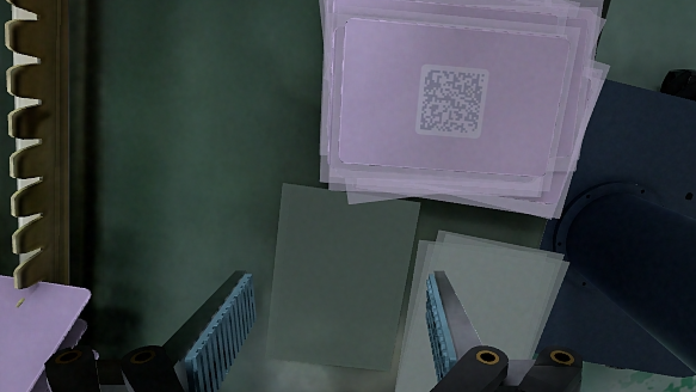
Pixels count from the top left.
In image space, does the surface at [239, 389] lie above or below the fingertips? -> The surface at [239, 389] appears below the fingertips in the image.
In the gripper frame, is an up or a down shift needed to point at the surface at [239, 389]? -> You'd move down.
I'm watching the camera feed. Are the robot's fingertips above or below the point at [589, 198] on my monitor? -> In the frame, the robot's fingertips are below the point at [589, 198].
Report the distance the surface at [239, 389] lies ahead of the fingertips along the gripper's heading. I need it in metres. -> 0.011 m along the approach axis.
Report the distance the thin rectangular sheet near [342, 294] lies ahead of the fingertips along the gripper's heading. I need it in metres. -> 0.012 m along the approach axis.
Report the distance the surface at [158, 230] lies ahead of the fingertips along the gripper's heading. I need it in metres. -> 0.011 m along the approach axis.
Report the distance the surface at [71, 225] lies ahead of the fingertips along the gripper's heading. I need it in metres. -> 0.009 m along the approach axis.
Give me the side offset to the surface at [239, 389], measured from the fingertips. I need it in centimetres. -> From here, 5.6 cm left.
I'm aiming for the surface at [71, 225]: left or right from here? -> Left, that's it.
